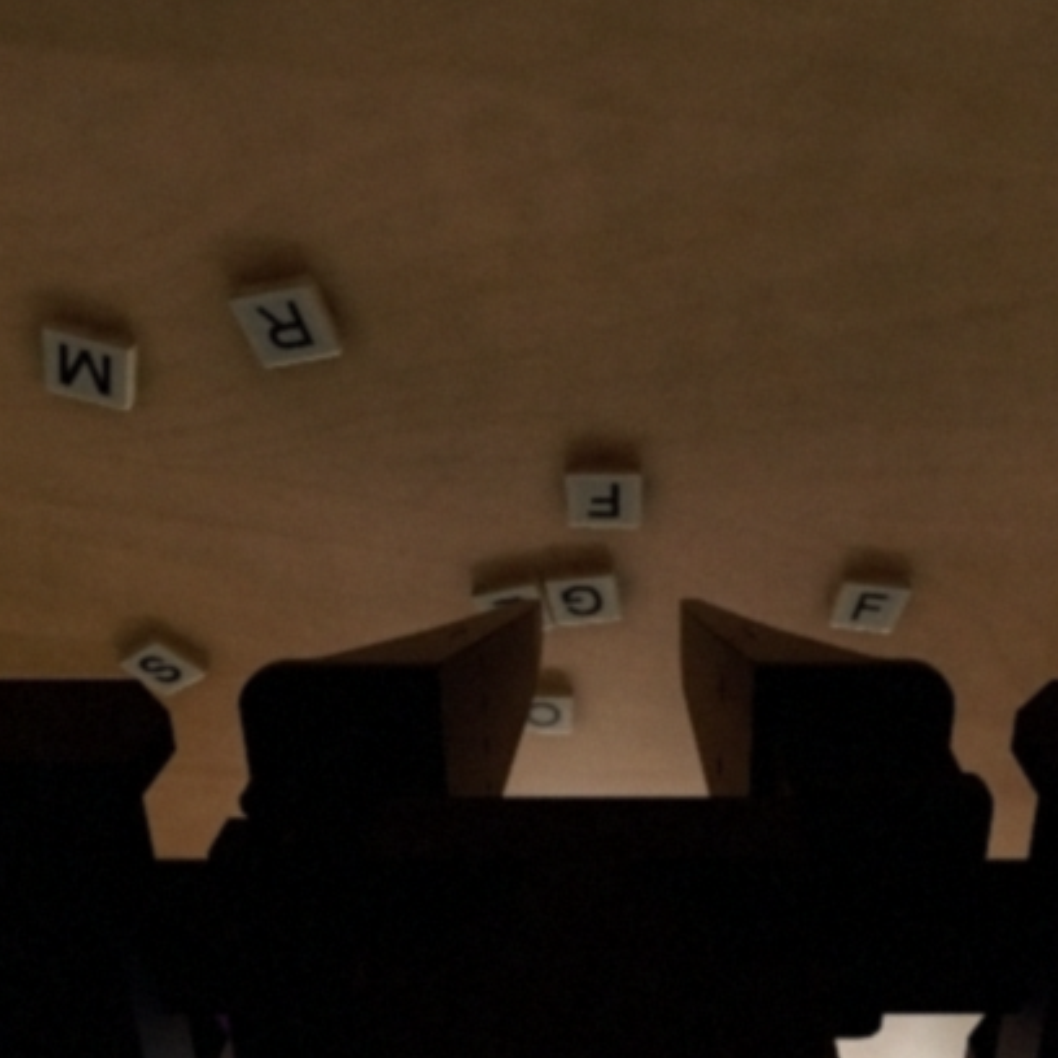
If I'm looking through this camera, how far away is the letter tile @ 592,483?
0.24 m.
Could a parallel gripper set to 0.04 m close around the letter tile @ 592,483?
Yes.
